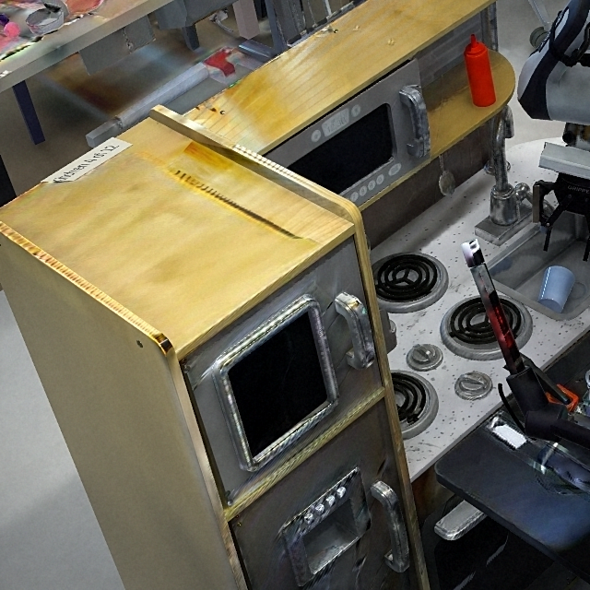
Which is farther from the spot the photo was taken from, the spot at (555, 246) or the door at (291, 360)? Answer: the spot at (555, 246)
If I'm looking through this camera, how far away is the stove knob at (472, 383) in m? Answer: 1.84 m
How far would I have to move to get from the door at (291, 360) to the tap spout at (507, 123) in a straight line in m? Answer: 0.75 m
How far into the scene is the blue cup at (557, 289), counting from the camera in m? Answer: 2.02 m
Is the tap spout at (507, 123) at less than 5 m from the camera? (Y/N) Answer: Y
Is the spot at (239, 160) nearer to the point the photo was taken from than the hanging utensil at (449, 185)? (Y/N) Answer: Y
